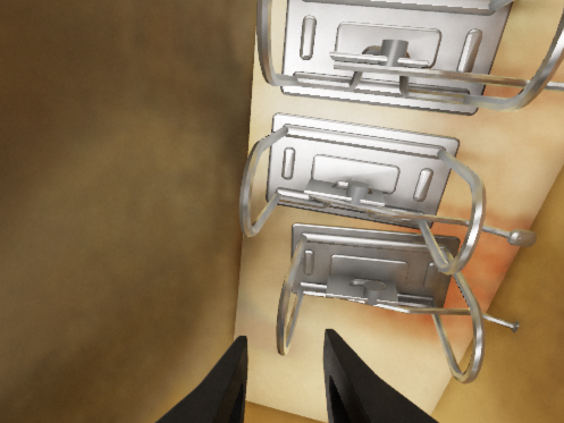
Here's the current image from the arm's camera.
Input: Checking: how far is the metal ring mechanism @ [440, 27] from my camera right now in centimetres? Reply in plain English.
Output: I'd estimate 12.4 centimeters.
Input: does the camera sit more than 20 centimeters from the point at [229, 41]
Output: No.
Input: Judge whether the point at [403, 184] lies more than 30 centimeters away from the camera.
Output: No.
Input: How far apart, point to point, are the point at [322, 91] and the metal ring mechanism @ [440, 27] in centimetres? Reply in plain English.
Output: Around 4.8 centimeters, point to point.
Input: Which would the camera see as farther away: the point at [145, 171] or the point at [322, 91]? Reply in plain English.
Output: The point at [322, 91] is the more distant one.
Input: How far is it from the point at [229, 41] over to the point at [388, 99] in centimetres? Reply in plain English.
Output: I get 6.6 centimeters.
